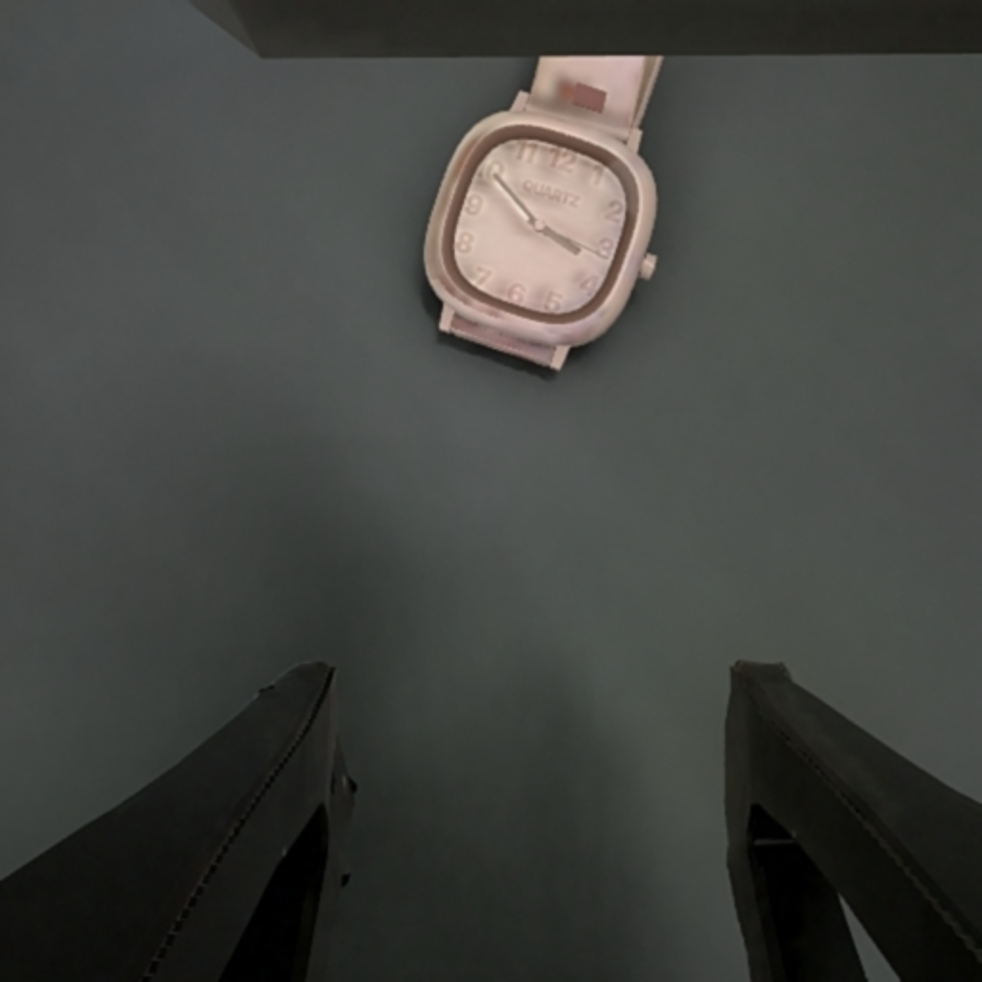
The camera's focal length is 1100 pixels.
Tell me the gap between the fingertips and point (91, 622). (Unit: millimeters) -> The gap is 94mm.
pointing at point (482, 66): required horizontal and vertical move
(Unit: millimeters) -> Jog 6mm to the left and 46mm up.
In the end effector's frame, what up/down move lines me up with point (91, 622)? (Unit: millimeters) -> The gripper should go 29mm down.
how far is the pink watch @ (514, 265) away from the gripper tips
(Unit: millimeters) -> 84mm in a straight line.
